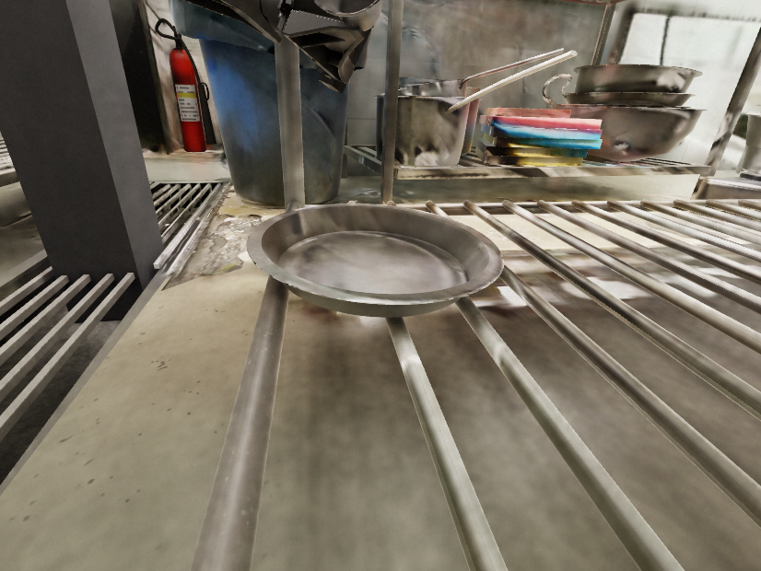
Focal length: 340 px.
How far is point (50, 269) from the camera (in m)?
0.657
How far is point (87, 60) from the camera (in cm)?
52.8
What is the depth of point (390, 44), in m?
0.758
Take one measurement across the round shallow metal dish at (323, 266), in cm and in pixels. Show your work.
Actual size ≈ 24.1 cm
Edge pixels: (247, 251), (502, 269)
Apparent size = sqrt((502 - 247)^2 + (269 - 251)^2) = 256 px
